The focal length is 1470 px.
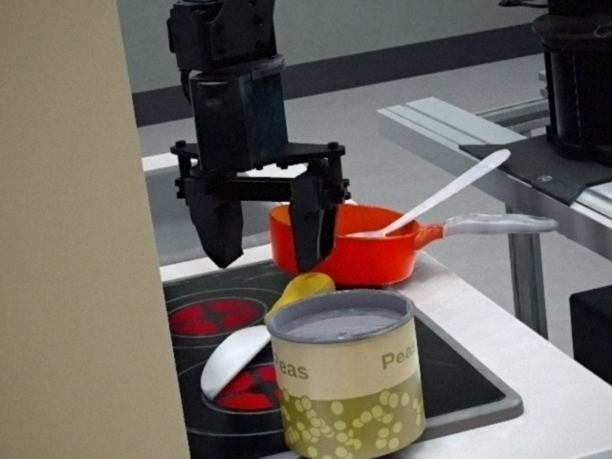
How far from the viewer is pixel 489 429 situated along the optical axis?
0.65 m

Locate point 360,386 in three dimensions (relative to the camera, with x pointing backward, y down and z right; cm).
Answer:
(-60.7, 6.5, 2.2)

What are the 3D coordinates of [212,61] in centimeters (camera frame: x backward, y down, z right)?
(-71.7, -8.2, -4.6)

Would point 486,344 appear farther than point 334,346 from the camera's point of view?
Yes

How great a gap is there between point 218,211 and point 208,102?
0.236 feet

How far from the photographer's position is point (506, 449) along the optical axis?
0.63 metres

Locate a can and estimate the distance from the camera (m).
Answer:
[339,390], 0.608 m

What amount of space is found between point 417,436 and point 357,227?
0.905 feet

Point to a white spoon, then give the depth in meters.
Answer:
(435,200), 0.872 meters

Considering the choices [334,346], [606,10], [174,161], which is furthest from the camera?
[174,161]

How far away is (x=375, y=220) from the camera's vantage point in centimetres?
88.6

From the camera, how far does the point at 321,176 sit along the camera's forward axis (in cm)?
74.2

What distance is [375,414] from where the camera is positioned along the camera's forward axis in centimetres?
61.2

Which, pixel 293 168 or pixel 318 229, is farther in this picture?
pixel 293 168

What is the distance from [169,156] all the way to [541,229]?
470 mm

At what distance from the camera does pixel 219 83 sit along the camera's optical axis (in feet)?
2.33

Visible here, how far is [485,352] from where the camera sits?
0.73m

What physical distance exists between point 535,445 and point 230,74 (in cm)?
23.6

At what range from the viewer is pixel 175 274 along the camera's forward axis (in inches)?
36.02
